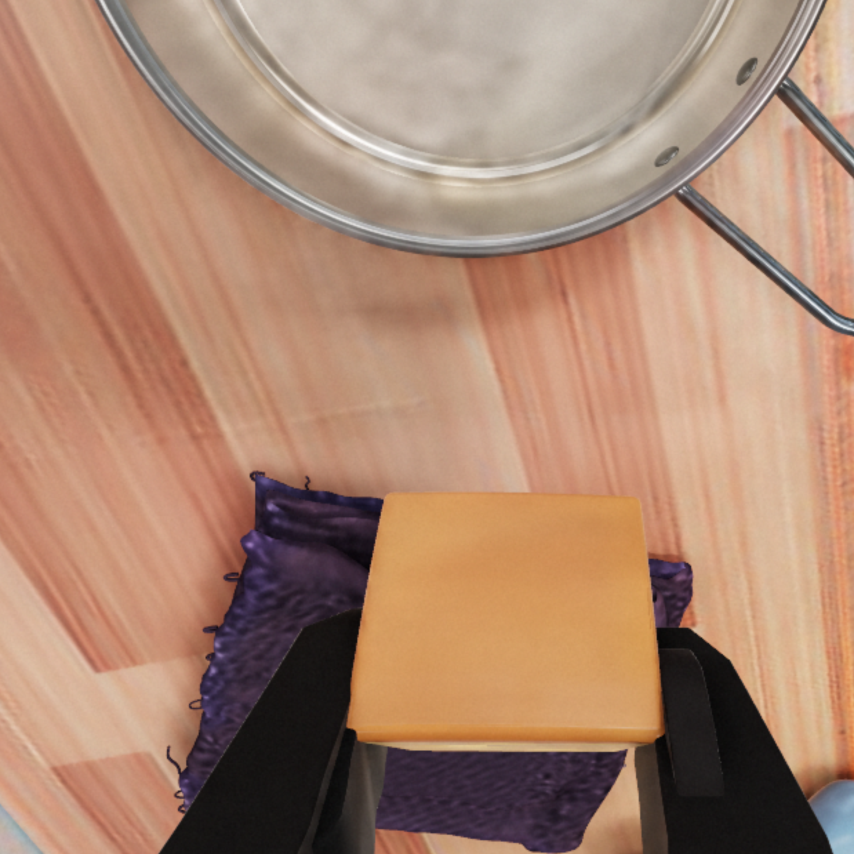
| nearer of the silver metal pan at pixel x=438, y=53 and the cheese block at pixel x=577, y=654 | The cheese block |
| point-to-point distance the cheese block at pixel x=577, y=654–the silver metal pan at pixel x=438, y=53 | 0.10 meters |
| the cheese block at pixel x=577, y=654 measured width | 0.04 meters |
